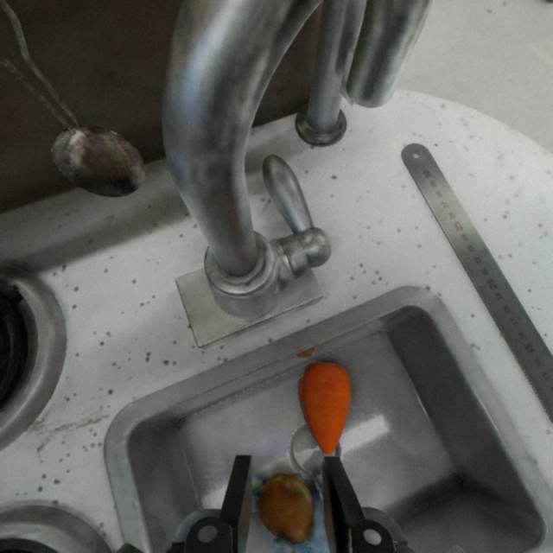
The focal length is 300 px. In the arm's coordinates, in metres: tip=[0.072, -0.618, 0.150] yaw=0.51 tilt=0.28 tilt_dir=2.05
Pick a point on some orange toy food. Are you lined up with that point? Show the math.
Orange toy food: at (320, 401)
Where the gripper would land: (279, 414)
Offset right in the image ≈ 0.033 m
Offset up in the image ≈ 0.012 m
Image right, in the arm's axes = (cos(yaw), sin(yaw)) = (cos(0.51), sin(0.51)) = (0.873, 0.488)
Image up, in the arm's axes = (-sin(yaw), cos(yaw)) = (-0.488, 0.873)
Move = offset right × image right + offset up × image up = 0.033 × (0.873, 0.488) + 0.012 × (-0.488, 0.873) = (0.023, 0.027) m
Goal = tip + move = (0.072, -0.618) + (0.023, 0.027) = (0.095, -0.591) m
Distance to move = √(0.023² + 0.027²) = 0.035 m
Lined up (within 0.02 m)? 0.035 ≥ 0.02, so no
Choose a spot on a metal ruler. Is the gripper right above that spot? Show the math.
Metal ruler: at (528, 359)
Where the gripper would land: (279, 414)
Offset right in the image ≈ 0.172 m
Offset up in the image ≈ 0.047 m
Image right, in the arm's axes = (cos(yaw), sin(yaw)) = (cos(0.51), sin(0.51)) = (0.873, 0.488)
Image up, in the arm's axes = (-sin(yaw), cos(yaw)) = (-0.488, 0.873)
Move = offset right × image right + offset up × image up = 0.172 × (0.873, 0.488) + 0.047 × (-0.488, 0.873) = (0.127, 0.125) m
Goal = tip + move = (0.072, -0.618) + (0.127, 0.125) = (0.199, -0.493) m
Distance to move = √(0.127² + 0.125²) = 0.178 m
Lined up (within 0.02 m)? 0.178 ≥ 0.02, so no
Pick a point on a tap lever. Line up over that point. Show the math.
Tap lever: at (308, 239)
Where the gripper would land: (279, 414)
Offset right in the image ≈ 0.014 m
Offset up in the image ≈ 0.115 m
Image right, in the arm's axes = (cos(yaw), sin(yaw)) = (cos(0.51), sin(0.51)) = (0.873, 0.488)
Image up, in the arm's axes = (-sin(yaw), cos(yaw)) = (-0.488, 0.873)
Move = offset right × image right + offset up × image up = 0.014 × (0.873, 0.488) + 0.115 × (-0.488, 0.873) = (-0.044, 0.107) m
Goal = tip + move = (0.072, -0.618) + (-0.044, 0.107) = (0.028, -0.511) m
Distance to move = √((-0.044)² + 0.107²) = 0.116 m
Lined up before moving (within 0.02 m)? 0.116 ≥ 0.02, so no
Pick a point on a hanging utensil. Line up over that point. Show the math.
Hanging utensil: at (83, 146)
Where the gripper would land: (279, 414)
Offset right in the image ≈ -0.099 m
Offset up in the image ≈ 0.147 m
Image right, in the arm's axes = (cos(yaw), sin(yaw)) = (cos(0.51), sin(0.51)) = (0.873, 0.488)
Image up, in the arm's axes = (-sin(yaw), cos(yaw)) = (-0.488, 0.873)
Move = offset right × image right + offset up × image up = -0.099 × (0.873, 0.488) + 0.147 × (-0.488, 0.873) = (-0.158, 0.080) m
Goal = tip + move = (0.072, -0.618) + (-0.158, 0.080) = (-0.086, -0.538) m
Distance to move = √((-0.158)² + 0.080²) = 0.177 m
Lined up before moving (within 0.02 m)? 0.177 ≥ 0.02, so no
